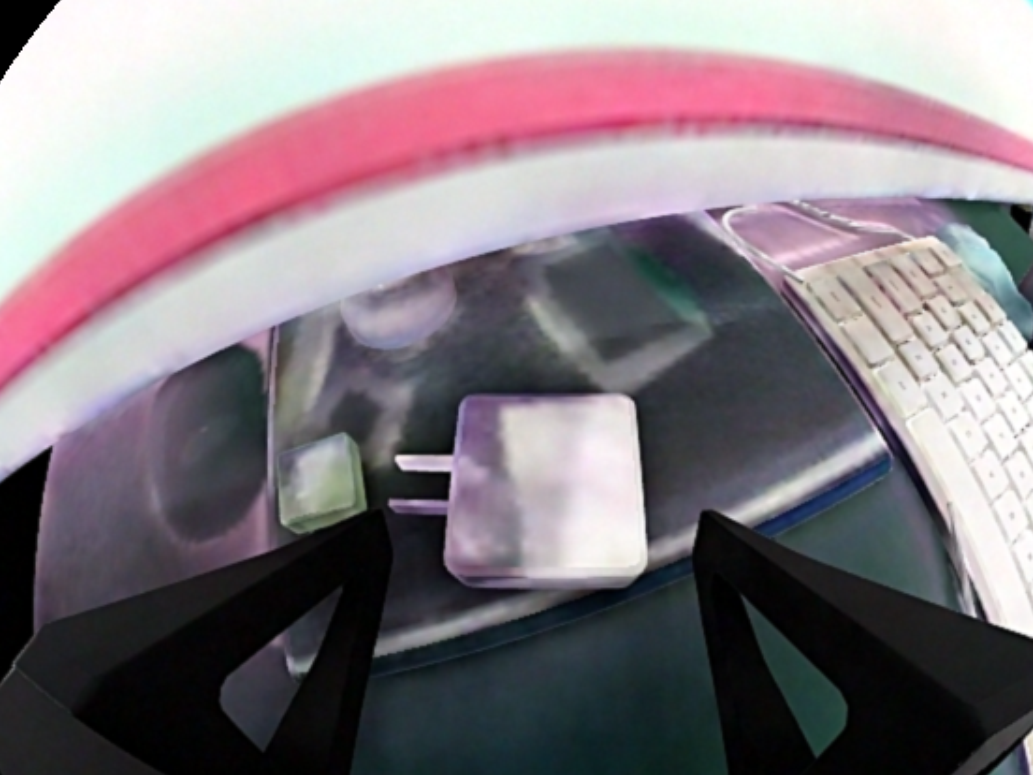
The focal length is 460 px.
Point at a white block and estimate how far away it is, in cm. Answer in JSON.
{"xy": [524, 526], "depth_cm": 9.9}
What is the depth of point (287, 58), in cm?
3.3
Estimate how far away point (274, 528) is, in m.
0.116
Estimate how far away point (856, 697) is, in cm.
3.8
